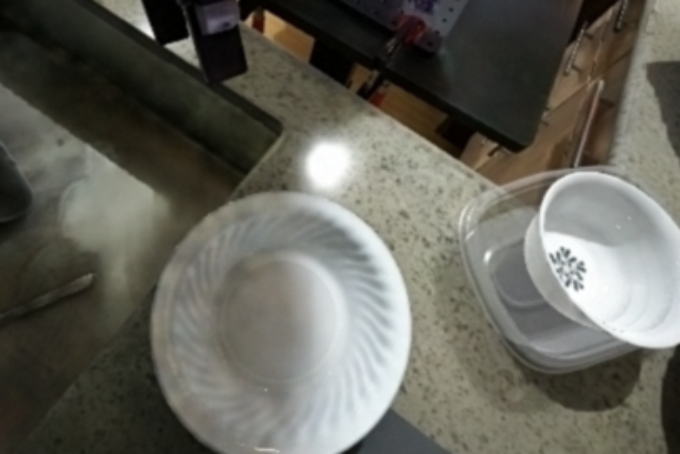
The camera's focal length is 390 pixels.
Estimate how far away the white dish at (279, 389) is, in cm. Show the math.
True size: about 17.9 cm
Edge pixels: (150, 331), (411, 331)
Apparent size = 411 - 150 = 261 px
Distance from the camera = focal length * true size / apparent size = 390 * 17.9 / 261 = 26.7 cm
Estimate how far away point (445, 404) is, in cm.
30.4
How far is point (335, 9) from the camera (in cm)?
48.1
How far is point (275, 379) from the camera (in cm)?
28.5
